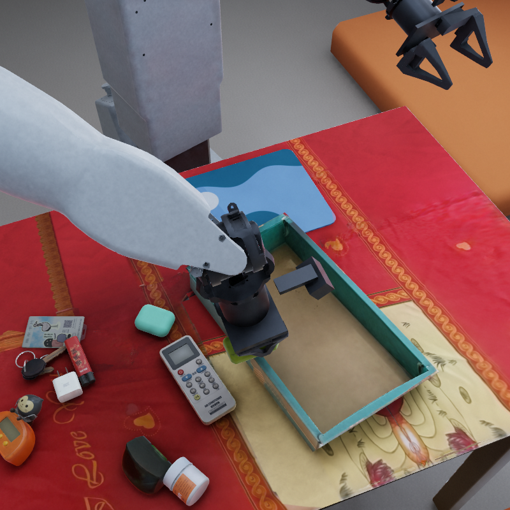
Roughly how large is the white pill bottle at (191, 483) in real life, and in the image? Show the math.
Actual span ≈ 4.0 cm
Edges: (179, 497), (201, 472)
Apparent span = √((201 - 179)² + (497 - 472)²) = 33 px
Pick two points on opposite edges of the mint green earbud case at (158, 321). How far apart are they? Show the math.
Actual span ≈ 5.4 cm
Edges: (138, 314), (171, 326)
Apparent span = √((171 - 138)² + (326 - 314)²) = 35 px
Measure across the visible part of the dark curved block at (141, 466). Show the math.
Actual span ≈ 5.2 cm
Edges: (128, 480), (158, 450)
Apparent span = √((158 - 128)² + (480 - 450)²) = 42 px
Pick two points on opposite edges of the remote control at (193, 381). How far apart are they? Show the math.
Actual span ≈ 5.4 cm
Edges: (181, 389), (213, 369)
Apparent span = √((213 - 181)² + (389 - 369)²) = 38 px
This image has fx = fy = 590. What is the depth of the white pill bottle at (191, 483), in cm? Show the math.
Depth = focal length × actual span / apparent span = 590 × 4.0 / 33 = 71.5 cm
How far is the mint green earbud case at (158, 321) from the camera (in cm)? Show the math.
Depth = focal length × actual span / apparent span = 590 × 5.4 / 35 = 91.0 cm
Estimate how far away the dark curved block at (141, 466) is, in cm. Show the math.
Depth = focal length × actual span / apparent span = 590 × 5.2 / 42 = 73.0 cm
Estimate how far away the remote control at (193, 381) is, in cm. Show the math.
Depth = focal length × actual span / apparent span = 590 × 5.4 / 38 = 83.8 cm
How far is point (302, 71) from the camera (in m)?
2.458
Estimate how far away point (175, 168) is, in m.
1.238
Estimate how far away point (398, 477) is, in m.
0.753
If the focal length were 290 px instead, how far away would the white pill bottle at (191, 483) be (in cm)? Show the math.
Depth = focal length × actual span / apparent span = 290 × 4.0 / 33 = 35.2 cm
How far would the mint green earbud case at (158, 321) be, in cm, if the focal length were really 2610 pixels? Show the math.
Depth = focal length × actual span / apparent span = 2610 × 5.4 / 35 = 402.7 cm
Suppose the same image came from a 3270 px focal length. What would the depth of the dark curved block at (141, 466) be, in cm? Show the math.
Depth = focal length × actual span / apparent span = 3270 × 5.2 / 42 = 404.9 cm
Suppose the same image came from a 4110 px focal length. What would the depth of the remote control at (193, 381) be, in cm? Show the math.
Depth = focal length × actual span / apparent span = 4110 × 5.4 / 38 = 584.1 cm
